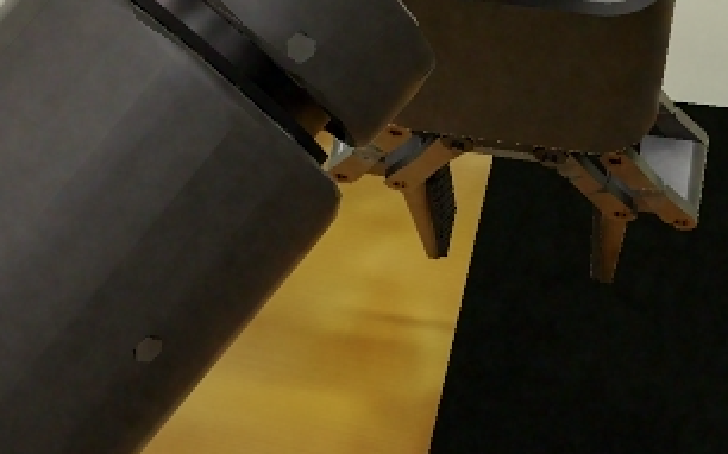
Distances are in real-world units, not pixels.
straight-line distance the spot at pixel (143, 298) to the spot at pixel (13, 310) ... 1.8 cm
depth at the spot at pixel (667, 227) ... 69.8 cm
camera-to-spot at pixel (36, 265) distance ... 21.8 cm
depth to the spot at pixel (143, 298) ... 22.3 cm
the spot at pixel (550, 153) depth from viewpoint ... 46.9 cm
